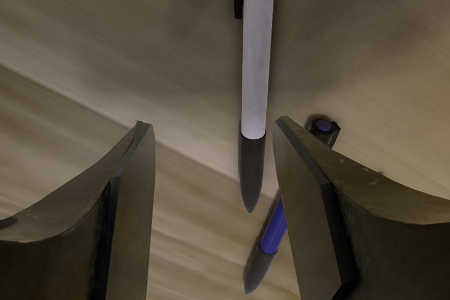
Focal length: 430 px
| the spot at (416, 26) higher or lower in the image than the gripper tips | Higher. |
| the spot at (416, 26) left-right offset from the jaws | Right by 7.3 cm. |
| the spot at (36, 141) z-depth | 19.5 cm. |
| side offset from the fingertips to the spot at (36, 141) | Left by 7.7 cm. |
